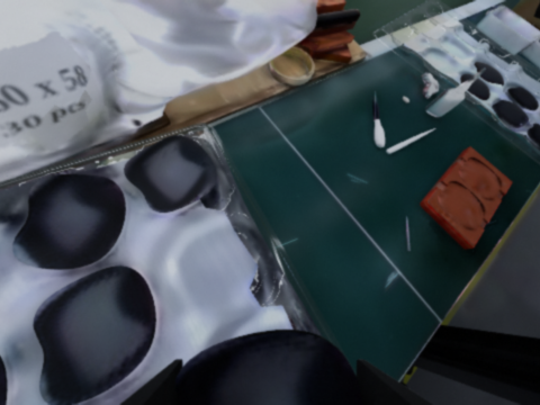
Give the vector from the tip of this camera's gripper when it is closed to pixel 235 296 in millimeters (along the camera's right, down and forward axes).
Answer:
(-30, 6, 91)

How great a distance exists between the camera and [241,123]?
36.2 centimetres

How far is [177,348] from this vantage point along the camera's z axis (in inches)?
6.37

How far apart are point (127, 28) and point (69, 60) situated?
123mm

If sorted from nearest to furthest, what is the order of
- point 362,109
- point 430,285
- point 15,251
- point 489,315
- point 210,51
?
point 15,251
point 210,51
point 430,285
point 362,109
point 489,315

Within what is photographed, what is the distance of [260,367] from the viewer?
3.59 inches

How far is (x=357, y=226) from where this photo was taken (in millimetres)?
340

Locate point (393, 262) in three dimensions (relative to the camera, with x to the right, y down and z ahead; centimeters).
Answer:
(17.4, 8.6, 33.1)

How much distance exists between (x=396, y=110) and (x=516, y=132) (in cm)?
28.5

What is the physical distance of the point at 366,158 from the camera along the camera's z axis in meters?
0.40

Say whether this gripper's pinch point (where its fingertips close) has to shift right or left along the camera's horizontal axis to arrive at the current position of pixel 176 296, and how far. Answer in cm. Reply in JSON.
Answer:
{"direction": "left", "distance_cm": 7.7}

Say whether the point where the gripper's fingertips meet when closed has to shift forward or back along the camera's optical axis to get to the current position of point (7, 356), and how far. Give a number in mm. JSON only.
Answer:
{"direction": "forward", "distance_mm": 37}

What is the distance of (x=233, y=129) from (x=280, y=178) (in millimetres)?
111

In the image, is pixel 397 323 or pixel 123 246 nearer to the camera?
pixel 123 246

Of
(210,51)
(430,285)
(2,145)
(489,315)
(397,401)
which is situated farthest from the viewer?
(489,315)

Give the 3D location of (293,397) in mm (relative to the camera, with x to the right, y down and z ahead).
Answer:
(9, 82, 94)

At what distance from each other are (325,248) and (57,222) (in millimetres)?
293

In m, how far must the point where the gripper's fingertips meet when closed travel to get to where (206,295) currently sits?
0.10

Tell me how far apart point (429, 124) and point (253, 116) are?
36.3cm

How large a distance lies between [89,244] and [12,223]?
0.07 metres

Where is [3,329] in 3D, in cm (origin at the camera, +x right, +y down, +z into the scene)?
(-18.4, 8.7, 13.9)

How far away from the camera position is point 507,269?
1.40m

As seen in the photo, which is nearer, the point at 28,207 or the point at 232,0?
the point at 28,207

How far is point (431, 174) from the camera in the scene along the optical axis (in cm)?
41.8

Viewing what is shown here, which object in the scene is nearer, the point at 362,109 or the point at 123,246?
the point at 123,246

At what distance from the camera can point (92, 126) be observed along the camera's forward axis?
24.4cm

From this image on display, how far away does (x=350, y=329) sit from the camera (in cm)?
28.1
